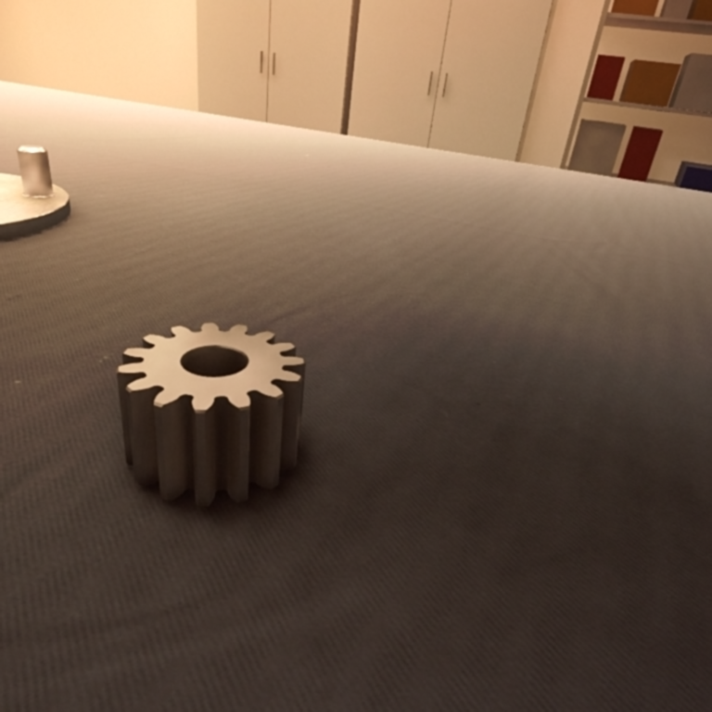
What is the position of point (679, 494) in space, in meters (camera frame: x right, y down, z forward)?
(0.085, 0.037, 0.144)

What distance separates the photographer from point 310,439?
0.147 m

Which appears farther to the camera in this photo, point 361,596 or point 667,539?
point 667,539

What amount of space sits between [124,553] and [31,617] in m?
0.018

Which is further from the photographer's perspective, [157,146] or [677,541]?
[157,146]

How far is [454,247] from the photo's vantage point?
0.335m

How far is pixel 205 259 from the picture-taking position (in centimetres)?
26.7

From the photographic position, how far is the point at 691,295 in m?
0.302

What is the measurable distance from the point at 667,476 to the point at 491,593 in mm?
73

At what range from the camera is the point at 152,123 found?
2.330 feet

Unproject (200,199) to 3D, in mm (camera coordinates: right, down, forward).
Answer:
(-106, -107, 373)

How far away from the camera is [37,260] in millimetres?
241

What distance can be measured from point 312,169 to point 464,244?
0.246 m

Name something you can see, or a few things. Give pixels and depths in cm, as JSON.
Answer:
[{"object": "silver carrier plate", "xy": [40, 212], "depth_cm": 27.7}, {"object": "metal gear", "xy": [232, 425], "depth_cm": 11.5}]

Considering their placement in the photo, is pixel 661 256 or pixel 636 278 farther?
pixel 661 256

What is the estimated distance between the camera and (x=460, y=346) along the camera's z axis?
210 mm

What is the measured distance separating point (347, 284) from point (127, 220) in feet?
0.471

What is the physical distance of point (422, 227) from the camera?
1.222ft
